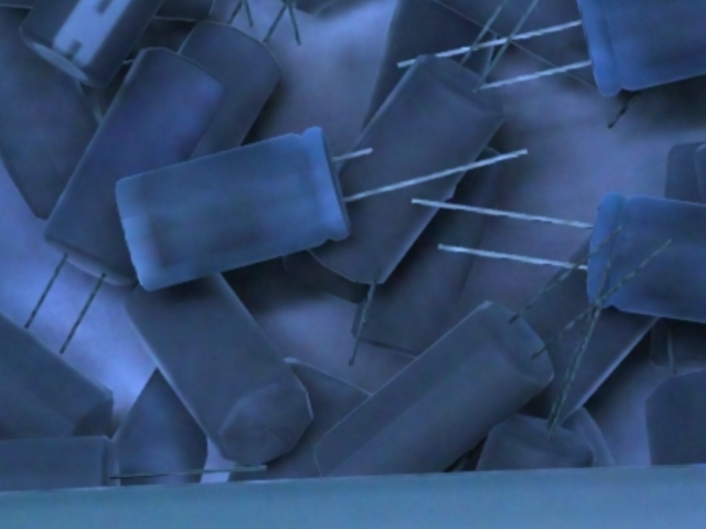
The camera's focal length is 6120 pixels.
The camera sees the spot at x=628, y=252 at a depth of 69 cm.
Measured from the camera, the spot at x=255, y=250 is 70 cm away.
In camera coordinates, the spot at x=276, y=40 has a depth of 73 cm.
In camera coordinates, the spot at x=77, y=355 has a depth of 73 cm.
The depth of the spot at x=314, y=250 is 71 cm.
